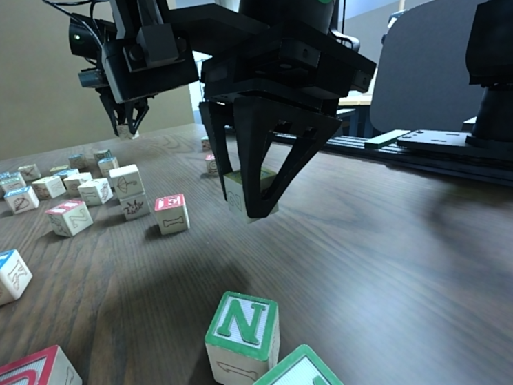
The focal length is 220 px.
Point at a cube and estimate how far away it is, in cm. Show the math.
Location: (236, 193)
Edge pixels: (227, 173), (249, 223)
Span in pixels = √((249 − 227)² + (223 − 173)²) = 55 px
Physical span ≈ 4.0 cm
Distance from the camera = focal length × physical span / span in pixels = 220 × 4.0 / 55 = 16.0 cm
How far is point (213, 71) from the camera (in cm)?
14.5
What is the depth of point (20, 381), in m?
0.095
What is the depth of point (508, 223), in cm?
18.9
